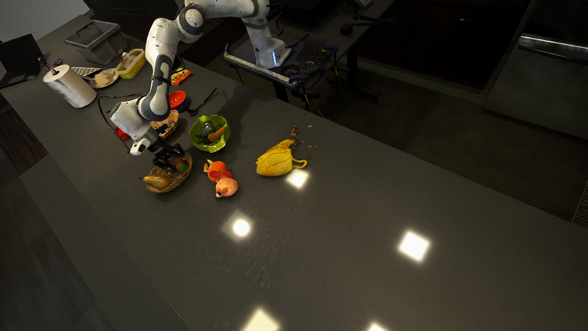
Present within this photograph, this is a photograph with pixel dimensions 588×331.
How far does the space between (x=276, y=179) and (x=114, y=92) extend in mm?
1348

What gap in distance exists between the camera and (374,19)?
3.680 feet

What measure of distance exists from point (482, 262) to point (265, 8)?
4.182 feet

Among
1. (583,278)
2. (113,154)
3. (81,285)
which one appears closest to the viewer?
(583,278)

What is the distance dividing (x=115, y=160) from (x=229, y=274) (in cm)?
90.9

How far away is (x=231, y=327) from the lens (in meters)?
0.842

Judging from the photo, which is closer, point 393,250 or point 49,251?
point 393,250

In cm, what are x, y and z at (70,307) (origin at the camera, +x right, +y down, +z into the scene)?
(-162.7, 103.4, 194.1)

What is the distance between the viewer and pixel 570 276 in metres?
0.748

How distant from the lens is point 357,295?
823 millimetres

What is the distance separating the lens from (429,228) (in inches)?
35.05

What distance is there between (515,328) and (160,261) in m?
1.138

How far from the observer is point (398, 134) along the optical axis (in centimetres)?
222.7

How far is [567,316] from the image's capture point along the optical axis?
27.69 inches

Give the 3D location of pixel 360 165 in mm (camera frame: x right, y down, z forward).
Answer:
(267, -1, 1076)

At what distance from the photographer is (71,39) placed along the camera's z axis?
196.4 cm

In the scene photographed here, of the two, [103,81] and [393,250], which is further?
[103,81]
